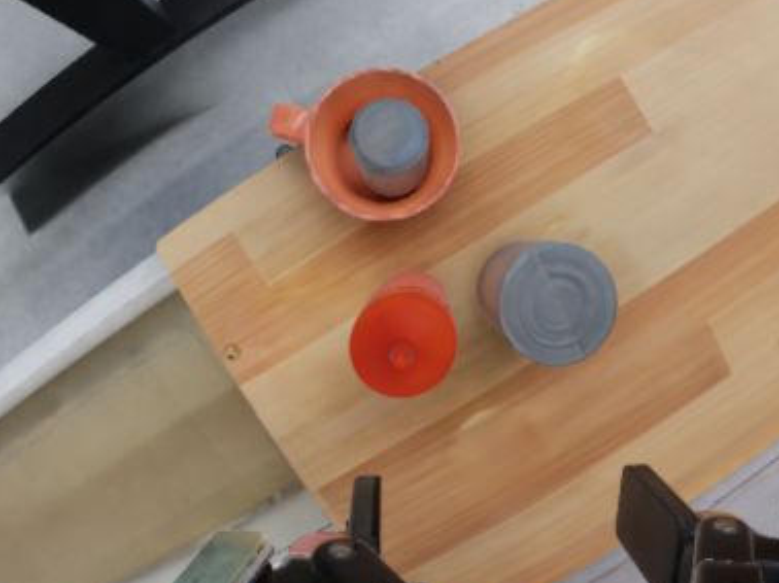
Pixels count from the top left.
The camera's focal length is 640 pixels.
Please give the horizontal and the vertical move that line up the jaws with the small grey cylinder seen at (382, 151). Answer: 32 mm to the left, then 95 mm up
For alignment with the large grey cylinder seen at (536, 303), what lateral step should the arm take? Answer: 21 mm to the right
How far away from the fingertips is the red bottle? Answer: 49 mm
